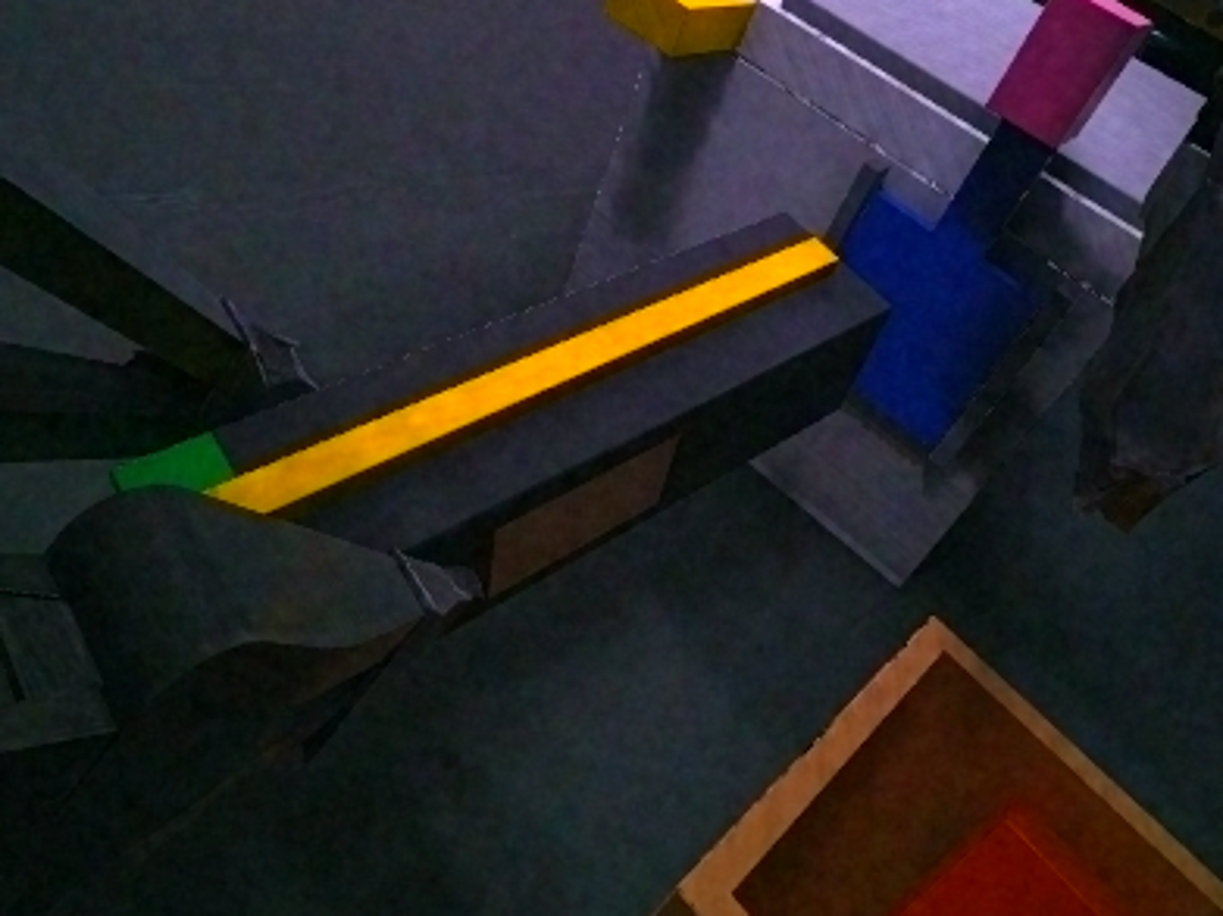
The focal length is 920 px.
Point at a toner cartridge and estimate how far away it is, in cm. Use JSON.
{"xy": [451, 442], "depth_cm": 15.2}
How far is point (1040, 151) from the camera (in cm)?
21.2
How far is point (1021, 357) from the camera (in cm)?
22.8
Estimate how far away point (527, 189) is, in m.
0.38
